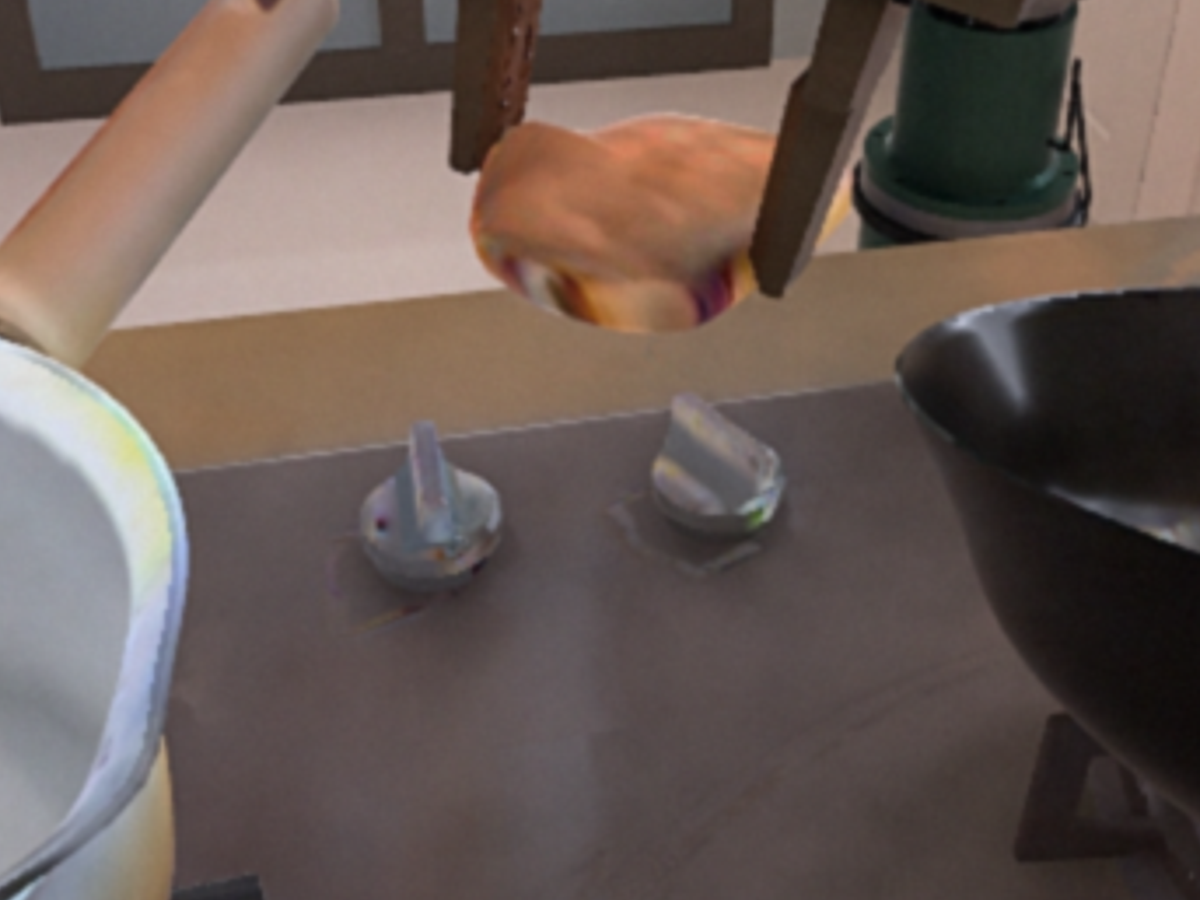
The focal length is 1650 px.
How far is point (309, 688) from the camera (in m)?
0.457
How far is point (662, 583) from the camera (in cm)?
49.8
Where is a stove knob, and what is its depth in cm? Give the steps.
Pixel: (460, 523)
Endpoints: (374, 562), (472, 474)
Apparent size = √((472 − 374)² + (562 − 474)²) = 132 px
Actual size ≈ 4.1 cm
Distance = focal length × actual size ÷ apparent size = 1650 × 4.1 ÷ 132 = 51.2 cm
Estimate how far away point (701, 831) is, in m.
0.421
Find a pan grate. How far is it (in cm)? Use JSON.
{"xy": [1093, 838], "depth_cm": 40.5}
